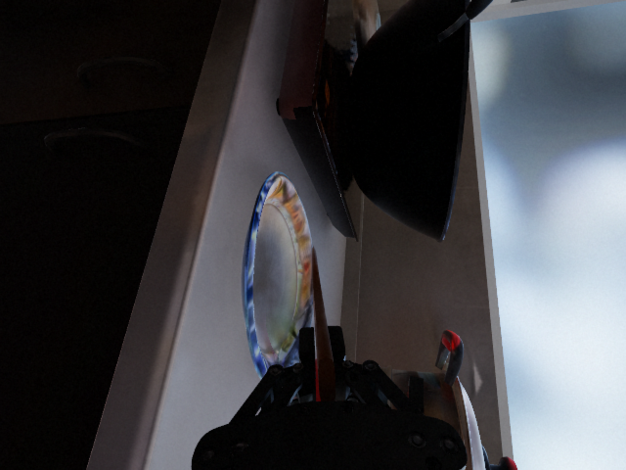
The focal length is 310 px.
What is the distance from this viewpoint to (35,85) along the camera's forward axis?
36.1 cm

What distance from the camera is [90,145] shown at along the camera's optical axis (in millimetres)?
300

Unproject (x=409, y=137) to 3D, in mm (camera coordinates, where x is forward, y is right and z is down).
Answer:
(333, 103, -104)

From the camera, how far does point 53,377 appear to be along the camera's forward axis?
0.717 feet

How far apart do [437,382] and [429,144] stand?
0.294 metres

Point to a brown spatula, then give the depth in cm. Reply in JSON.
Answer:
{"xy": [325, 381], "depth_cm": 13.2}

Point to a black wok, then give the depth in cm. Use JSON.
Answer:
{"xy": [429, 85], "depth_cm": 30.7}

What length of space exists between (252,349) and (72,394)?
0.128m

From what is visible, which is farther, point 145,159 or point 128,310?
point 145,159

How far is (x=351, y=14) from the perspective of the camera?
0.449 m

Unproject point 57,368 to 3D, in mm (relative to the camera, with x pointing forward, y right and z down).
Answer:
(220, -181, 94)

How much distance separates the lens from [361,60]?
15.37 inches

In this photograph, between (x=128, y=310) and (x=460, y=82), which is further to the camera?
(x=460, y=82)

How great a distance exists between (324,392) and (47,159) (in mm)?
349

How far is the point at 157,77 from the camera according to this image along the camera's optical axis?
12.33 inches

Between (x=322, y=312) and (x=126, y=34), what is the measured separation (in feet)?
1.280

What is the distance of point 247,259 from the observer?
0.642 feet

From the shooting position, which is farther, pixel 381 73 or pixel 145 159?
pixel 381 73

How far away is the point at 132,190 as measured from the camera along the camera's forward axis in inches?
10.46
